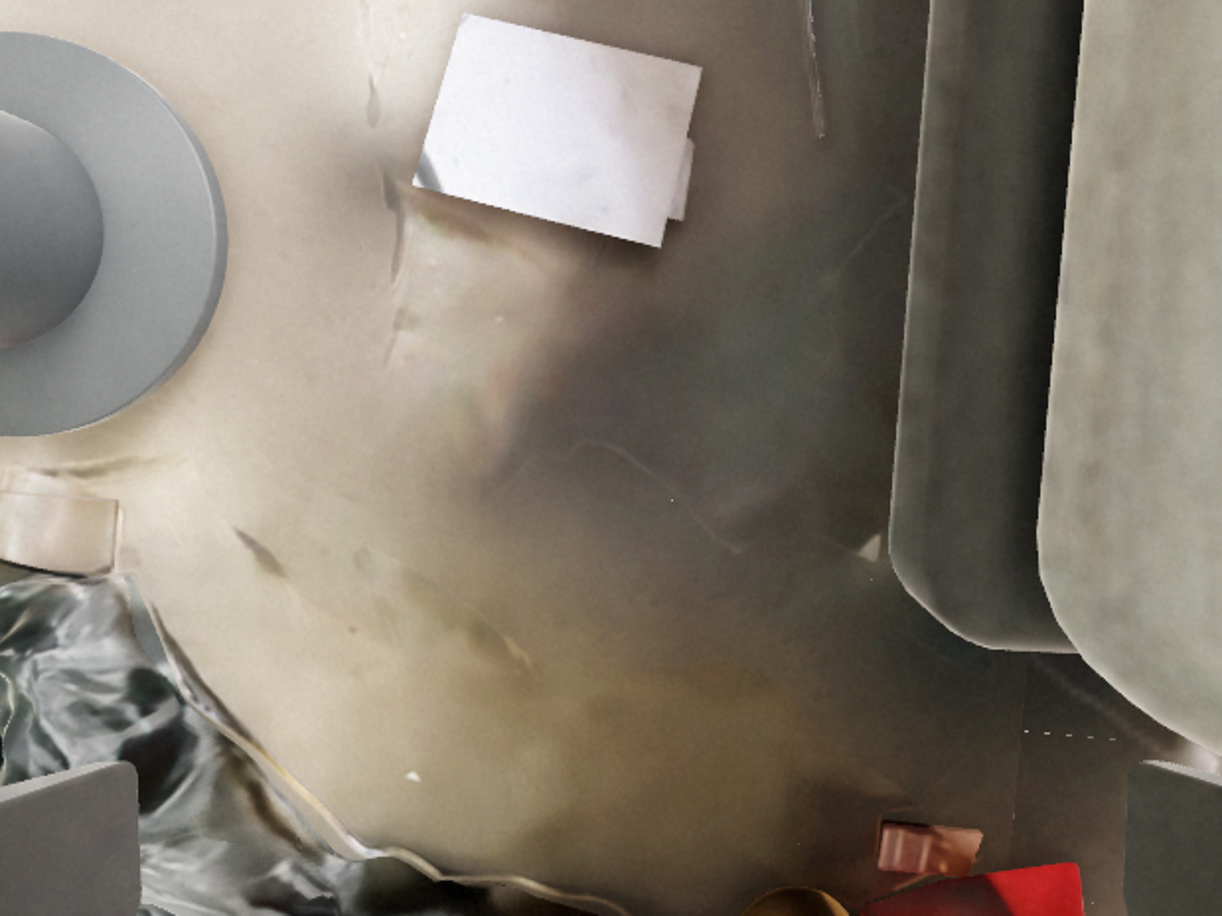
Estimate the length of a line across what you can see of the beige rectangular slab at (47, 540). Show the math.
Physical size ~ 3.1 cm
Opposite edges: (45, 568), (51, 494)
Apparent size = sqrt((51 - 45)**2 + (568 - 494)**2) = 74 px
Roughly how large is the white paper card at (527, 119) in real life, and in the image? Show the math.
Physical size ~ 10.6 cm
Opposite edges: (438, 97), (692, 160)
Apparent size = sqrt((692 - 438)**2 + (160 - 97)**2) = 262 px
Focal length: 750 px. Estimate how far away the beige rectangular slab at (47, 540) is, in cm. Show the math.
Depth = focal length * physical size / apparent size = 750 * 3.1 / 74 = 31.4 cm
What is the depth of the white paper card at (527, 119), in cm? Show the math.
Depth = focal length * physical size / apparent size = 750 * 10.6 / 262 = 30.3 cm
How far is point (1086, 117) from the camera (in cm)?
18.1
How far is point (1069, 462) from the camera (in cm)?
17.9
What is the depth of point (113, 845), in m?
0.065
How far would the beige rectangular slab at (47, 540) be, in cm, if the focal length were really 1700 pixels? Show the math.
Depth = focal length * physical size / apparent size = 1700 * 3.1 / 74 = 71.2 cm
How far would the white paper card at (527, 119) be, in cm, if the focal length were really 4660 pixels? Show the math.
Depth = focal length * physical size / apparent size = 4660 * 10.6 / 262 = 188.5 cm
